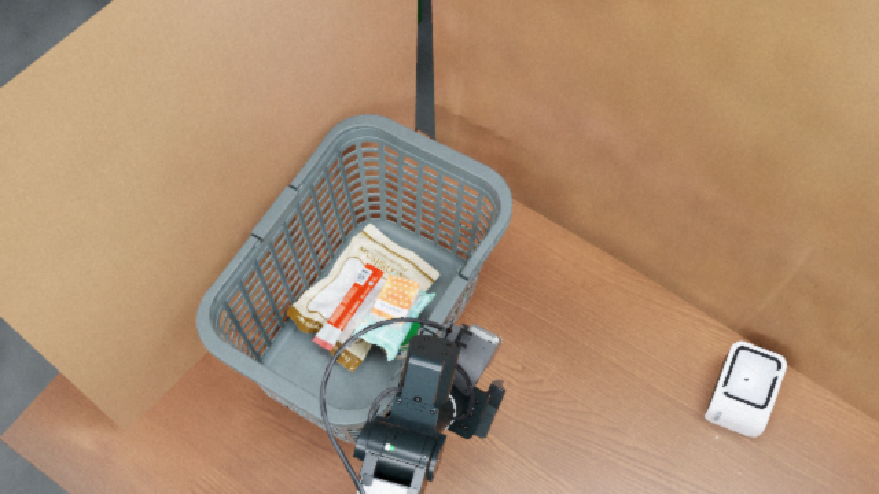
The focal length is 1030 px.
The white barcode scanner @ x=739, y=400 width (m)? 0.09 m
What is the distance between the camera and the red packet @ x=363, y=280 (m)? 1.64 m
i need the depth for the white barcode scanner @ x=739, y=400
Give it in m. 1.54 m
I want to know how far the grey plastic basket @ x=291, y=376 is from the camera. Give it in m. 1.60 m
Along whichever side is longest, how long is the white barcode scanner @ x=739, y=400 (m)? 0.13 m
